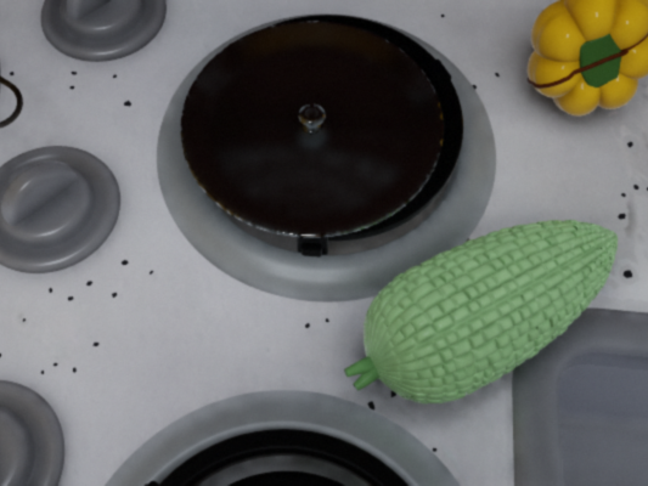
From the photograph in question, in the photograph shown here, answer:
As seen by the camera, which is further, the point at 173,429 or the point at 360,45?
the point at 360,45

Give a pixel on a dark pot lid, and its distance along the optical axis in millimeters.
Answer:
[286, 162], 253 millimeters

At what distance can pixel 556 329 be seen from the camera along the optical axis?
0.723 ft

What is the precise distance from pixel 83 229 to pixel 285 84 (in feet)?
0.30

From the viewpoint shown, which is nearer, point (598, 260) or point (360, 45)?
point (598, 260)

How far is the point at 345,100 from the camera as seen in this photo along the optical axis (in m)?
0.27

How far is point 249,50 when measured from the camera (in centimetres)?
27.3

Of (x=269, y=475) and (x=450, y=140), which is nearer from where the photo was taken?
(x=269, y=475)

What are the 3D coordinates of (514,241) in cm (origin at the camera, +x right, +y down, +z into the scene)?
(5.8, -0.1, 22.3)

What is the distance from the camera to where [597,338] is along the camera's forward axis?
0.25 meters

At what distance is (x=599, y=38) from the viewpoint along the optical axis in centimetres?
25.8

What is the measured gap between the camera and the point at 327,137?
0.26 metres

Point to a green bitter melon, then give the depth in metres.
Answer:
(450, 356), 0.205 metres

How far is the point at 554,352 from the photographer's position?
0.798 feet

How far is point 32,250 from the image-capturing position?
258mm

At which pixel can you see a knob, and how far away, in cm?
(73, 207), 25.9 cm

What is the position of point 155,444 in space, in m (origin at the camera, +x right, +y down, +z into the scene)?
(-0.052, 0.062, 0.224)

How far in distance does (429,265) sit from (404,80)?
82mm

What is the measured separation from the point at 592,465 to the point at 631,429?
0.92 inches

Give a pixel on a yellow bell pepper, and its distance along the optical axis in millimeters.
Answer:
(585, 44), 260 millimeters

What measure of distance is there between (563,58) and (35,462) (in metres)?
0.23
